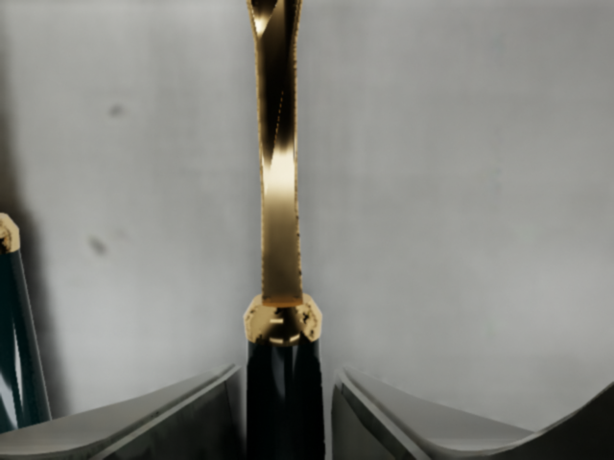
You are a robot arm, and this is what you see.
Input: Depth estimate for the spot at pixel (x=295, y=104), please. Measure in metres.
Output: 0.092 m.
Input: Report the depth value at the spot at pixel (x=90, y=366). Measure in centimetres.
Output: 13.6 cm.
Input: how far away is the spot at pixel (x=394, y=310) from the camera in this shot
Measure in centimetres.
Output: 13.3 cm.
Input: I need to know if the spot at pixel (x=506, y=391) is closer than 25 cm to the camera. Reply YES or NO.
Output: YES.
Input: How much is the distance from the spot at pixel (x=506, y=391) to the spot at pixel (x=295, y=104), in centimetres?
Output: 7.6 cm.
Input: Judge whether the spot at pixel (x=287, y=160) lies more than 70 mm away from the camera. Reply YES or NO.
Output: YES.
